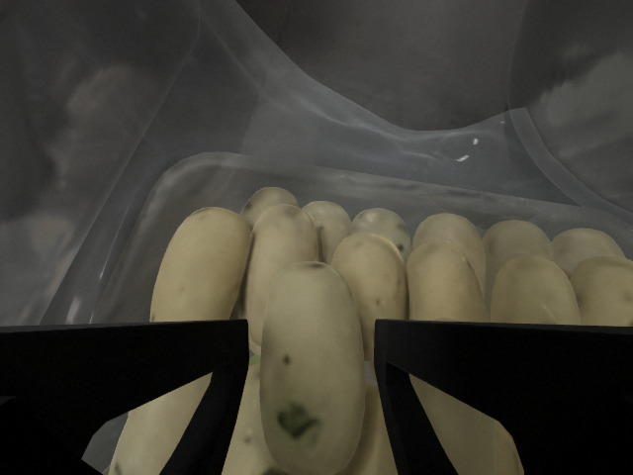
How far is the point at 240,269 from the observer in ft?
0.410

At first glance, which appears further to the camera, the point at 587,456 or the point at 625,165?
the point at 625,165

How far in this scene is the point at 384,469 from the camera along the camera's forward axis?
0.090m

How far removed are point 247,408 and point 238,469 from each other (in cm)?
1.6

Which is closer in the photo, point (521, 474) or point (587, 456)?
point (587, 456)

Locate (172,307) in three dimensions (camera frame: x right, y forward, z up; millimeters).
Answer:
(-52, 111, -25)

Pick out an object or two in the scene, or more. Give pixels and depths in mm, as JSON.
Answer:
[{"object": "pale yellow oval food", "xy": [200, 283], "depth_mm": 113}, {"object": "cream dough ball", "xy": [301, 387], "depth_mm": 78}]

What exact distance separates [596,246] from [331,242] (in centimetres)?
11.9

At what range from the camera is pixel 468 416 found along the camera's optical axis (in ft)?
0.255

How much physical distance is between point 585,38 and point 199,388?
187mm

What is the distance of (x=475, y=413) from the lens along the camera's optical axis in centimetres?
7.9

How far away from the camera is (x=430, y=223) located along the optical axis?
14.9 centimetres

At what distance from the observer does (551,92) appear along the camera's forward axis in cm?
13.9

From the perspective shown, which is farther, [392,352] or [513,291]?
[513,291]

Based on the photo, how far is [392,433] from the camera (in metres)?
0.070

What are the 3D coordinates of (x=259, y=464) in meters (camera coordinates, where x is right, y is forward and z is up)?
(-0.017, 0.092, -0.068)

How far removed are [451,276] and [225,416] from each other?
0.292 ft

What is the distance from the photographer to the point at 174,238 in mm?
122
